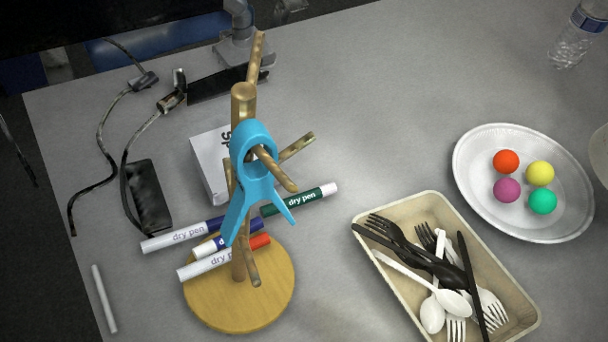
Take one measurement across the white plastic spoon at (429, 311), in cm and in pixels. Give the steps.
Real span ≈ 4.0 cm
Endpoints: (423, 301), (440, 329)
Apparent span = sqrt((440 - 423)^2 + (329 - 301)^2) = 33 px
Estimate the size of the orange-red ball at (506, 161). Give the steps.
Real span ≈ 3.8 cm
Endpoints: (494, 167), (517, 156)
Apparent span = sqrt((517 - 494)^2 + (167 - 156)^2) = 25 px
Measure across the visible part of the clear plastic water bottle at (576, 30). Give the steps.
Real span ≈ 5.8 cm
Endpoints: (566, 24), (593, 42)
Apparent span = sqrt((593 - 566)^2 + (42 - 24)^2) = 32 px
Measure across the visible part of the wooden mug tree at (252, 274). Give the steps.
Real span ≈ 13.9 cm
Endpoints: (207, 325), (280, 244)
Apparent span = sqrt((280 - 207)^2 + (325 - 244)^2) = 109 px
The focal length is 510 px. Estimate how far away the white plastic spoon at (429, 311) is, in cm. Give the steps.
Distance = focal length * real span / apparent span = 510 * 4.0 / 33 = 61.8 cm
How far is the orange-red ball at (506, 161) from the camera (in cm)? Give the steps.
Distance = focal length * real span / apparent span = 510 * 3.8 / 25 = 77.5 cm
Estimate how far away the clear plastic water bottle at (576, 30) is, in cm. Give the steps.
Distance = focal length * real span / apparent span = 510 * 5.8 / 32 = 92.4 cm
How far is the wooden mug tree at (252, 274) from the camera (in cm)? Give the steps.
Distance = focal length * real span / apparent span = 510 * 13.9 / 109 = 65.0 cm
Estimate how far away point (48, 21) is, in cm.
65.1
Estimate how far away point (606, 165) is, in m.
0.68
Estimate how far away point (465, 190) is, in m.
0.76
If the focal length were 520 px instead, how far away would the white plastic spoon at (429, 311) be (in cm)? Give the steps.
Distance = focal length * real span / apparent span = 520 * 4.0 / 33 = 63.0 cm
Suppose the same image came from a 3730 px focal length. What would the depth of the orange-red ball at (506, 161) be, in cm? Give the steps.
Distance = focal length * real span / apparent span = 3730 * 3.8 / 25 = 567.0 cm
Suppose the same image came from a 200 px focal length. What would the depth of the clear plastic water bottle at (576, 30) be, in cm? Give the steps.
Distance = focal length * real span / apparent span = 200 * 5.8 / 32 = 36.2 cm
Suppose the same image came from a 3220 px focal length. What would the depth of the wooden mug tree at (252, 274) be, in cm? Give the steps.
Distance = focal length * real span / apparent span = 3220 * 13.9 / 109 = 410.6 cm
